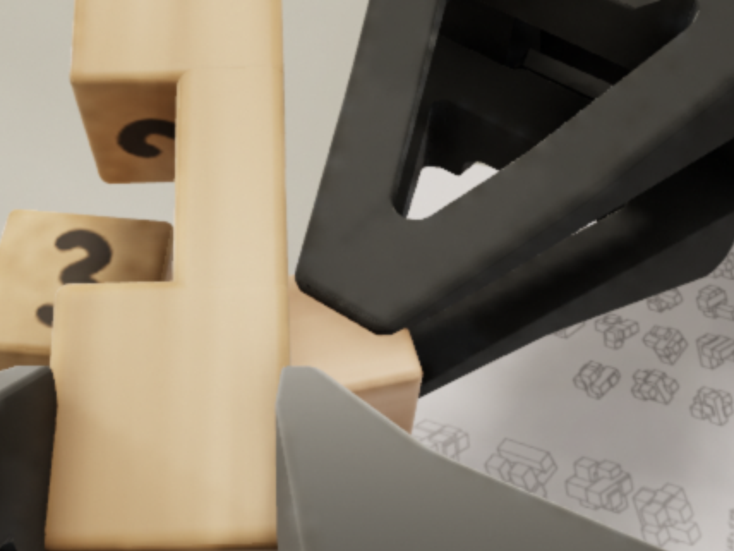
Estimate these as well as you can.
Which has the lower depth value, the spot at (x=110, y=500) or the spot at (x=710, y=100)?
[A] the spot at (x=110, y=500)
[B] the spot at (x=710, y=100)
Answer: [A] the spot at (x=110, y=500)
Could you tell me how far apart the spot at (x=710, y=100) and the spot at (x=208, y=121) really are?
[A] 4 cm
[B] 6 cm
[C] 8 cm
Answer: [C] 8 cm
Which one is more in the foreground, the spot at (x=700, y=496) or the spot at (x=136, y=387)?
[A] the spot at (x=700, y=496)
[B] the spot at (x=136, y=387)
Answer: [B] the spot at (x=136, y=387)
ok so the spot at (x=165, y=488) and the spot at (x=619, y=108), which one is further away from the camera in this shot
[A] the spot at (x=619, y=108)
[B] the spot at (x=165, y=488)
Answer: [A] the spot at (x=619, y=108)
How far off is the spot at (x=700, y=496) from the spot at (x=165, y=488)?
[A] 16 cm
[B] 28 cm
Answer: [B] 28 cm
